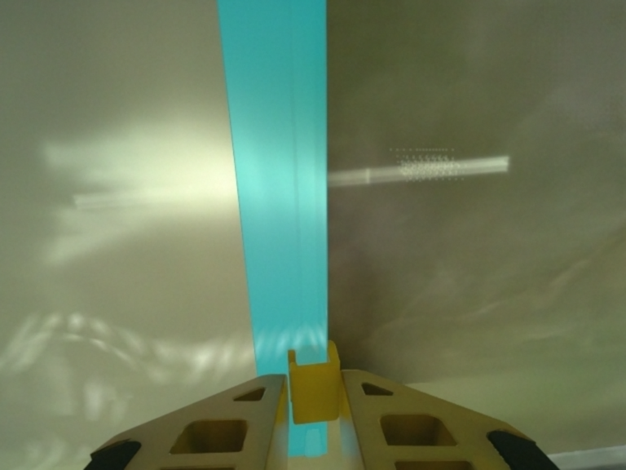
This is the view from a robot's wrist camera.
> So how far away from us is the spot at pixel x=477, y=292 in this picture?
around 9.3 centimeters
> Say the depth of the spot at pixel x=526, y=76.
around 7.2 centimeters
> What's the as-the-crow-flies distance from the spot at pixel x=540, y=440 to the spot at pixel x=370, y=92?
around 10.6 centimeters
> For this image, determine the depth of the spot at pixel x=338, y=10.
around 6.5 centimeters
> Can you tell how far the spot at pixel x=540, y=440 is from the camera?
around 12.0 centimeters
